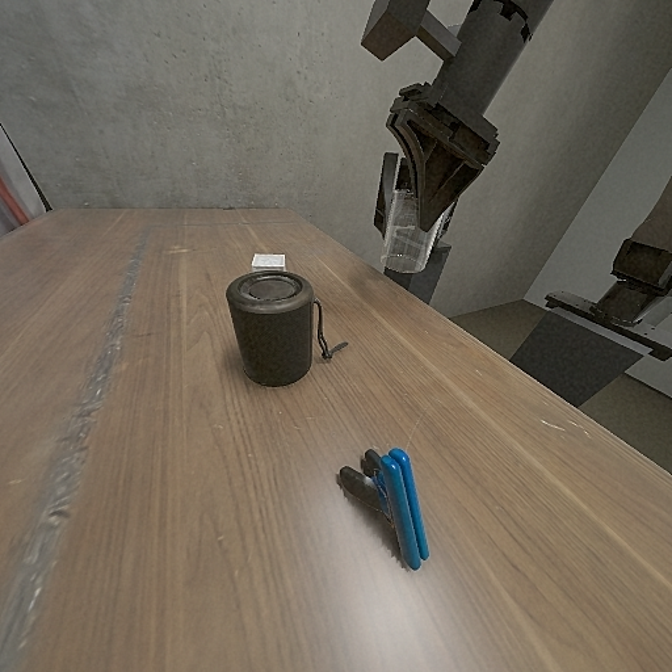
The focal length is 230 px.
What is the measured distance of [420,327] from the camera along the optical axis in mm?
362

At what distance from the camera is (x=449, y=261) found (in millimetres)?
1628

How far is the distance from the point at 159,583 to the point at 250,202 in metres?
1.060

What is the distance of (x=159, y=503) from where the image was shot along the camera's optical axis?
162 mm

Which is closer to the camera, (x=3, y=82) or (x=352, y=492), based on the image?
(x=352, y=492)

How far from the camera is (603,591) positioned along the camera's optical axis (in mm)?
146

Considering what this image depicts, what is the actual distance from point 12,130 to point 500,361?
4.107ft

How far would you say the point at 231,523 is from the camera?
0.515ft

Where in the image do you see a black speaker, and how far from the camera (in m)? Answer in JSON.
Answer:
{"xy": [277, 358], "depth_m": 0.219}

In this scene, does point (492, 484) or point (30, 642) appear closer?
point (30, 642)

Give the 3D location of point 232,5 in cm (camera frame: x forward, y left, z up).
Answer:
(63.1, 28.6, 91.7)

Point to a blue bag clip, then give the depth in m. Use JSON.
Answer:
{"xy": [399, 502], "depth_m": 0.131}

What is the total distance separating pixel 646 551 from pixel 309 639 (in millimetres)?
242

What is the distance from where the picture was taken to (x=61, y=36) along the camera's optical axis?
552 mm

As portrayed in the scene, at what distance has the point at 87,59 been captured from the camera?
1.916ft

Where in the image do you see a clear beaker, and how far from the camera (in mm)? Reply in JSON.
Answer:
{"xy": [412, 257], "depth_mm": 318}

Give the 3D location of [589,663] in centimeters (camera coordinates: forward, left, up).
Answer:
(12.4, -13.8, -17.8)

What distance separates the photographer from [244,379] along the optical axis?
0.253 meters

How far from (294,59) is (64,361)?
3.482 ft

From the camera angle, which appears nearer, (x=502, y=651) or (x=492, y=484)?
(x=502, y=651)
